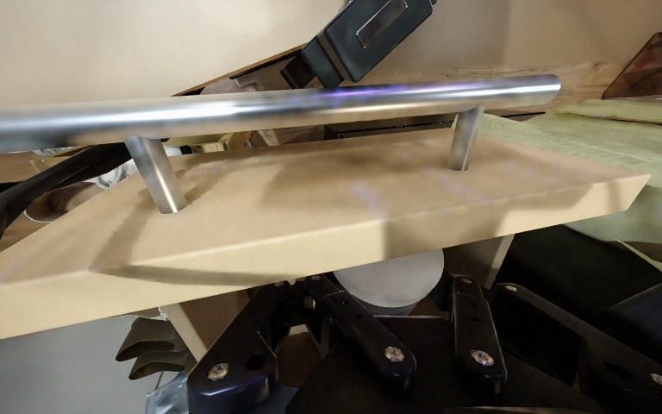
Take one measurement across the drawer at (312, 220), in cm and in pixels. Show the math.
True size ~ 23.0 cm
Edge pixels: (22, 238), (632, 202)
Size in pixels = sqrt((632 - 22)**2 + (238 - 202)**2) = 611 px
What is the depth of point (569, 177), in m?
0.09
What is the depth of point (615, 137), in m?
0.24
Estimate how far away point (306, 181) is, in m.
0.10
